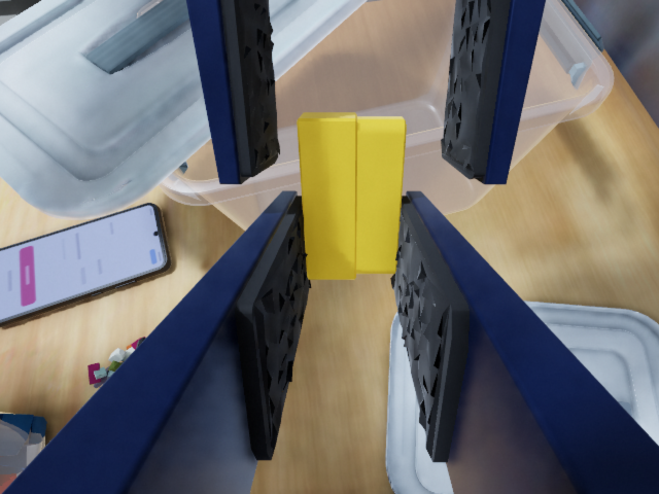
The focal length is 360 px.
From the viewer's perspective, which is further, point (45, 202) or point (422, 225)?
point (45, 202)

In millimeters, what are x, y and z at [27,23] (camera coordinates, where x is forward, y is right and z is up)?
(272, -216, 160)

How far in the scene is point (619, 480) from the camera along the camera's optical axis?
0.067 ft

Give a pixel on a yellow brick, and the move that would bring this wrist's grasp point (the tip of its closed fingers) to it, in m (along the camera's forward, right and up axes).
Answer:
[344,233], offset (-0.010, -0.002, 0.002)

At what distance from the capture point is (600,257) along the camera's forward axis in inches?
13.69

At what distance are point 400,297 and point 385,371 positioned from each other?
263 millimetres

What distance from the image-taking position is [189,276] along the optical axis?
0.364 metres

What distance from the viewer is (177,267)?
0.369 m

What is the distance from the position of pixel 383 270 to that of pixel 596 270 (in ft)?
1.183

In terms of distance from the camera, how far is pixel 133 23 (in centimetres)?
26.2

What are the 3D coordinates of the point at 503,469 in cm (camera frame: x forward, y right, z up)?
(3.1, 1.5, -1.9)

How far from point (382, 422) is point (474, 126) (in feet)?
0.973

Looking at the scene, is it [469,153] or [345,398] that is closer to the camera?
[469,153]

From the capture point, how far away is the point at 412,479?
28.5 cm

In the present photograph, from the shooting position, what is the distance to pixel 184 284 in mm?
361

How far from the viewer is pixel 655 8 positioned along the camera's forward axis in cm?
38.4

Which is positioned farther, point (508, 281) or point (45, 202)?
point (508, 281)

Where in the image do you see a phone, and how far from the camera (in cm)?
[11,298], 35.4 cm

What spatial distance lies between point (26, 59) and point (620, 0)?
61.3 cm
